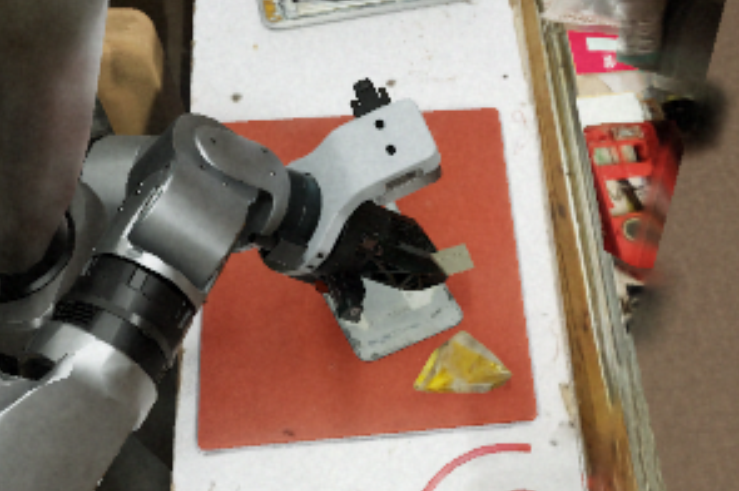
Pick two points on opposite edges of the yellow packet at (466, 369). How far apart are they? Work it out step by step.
Actual size: about 4.0 cm
Edges: (443, 393), (488, 348)
Size in the image = sqrt((488 - 443)^2 + (393 - 348)^2) = 64 px
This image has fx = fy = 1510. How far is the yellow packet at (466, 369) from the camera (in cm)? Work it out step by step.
Depth = focal length * actual size / size in the image = 1510 * 4.0 / 64 = 94.4 cm
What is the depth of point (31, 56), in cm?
74.5
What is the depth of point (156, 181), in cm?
74.0
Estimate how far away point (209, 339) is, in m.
0.947
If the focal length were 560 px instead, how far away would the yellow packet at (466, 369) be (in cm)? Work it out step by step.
Depth = focal length * actual size / size in the image = 560 * 4.0 / 64 = 35.0 cm
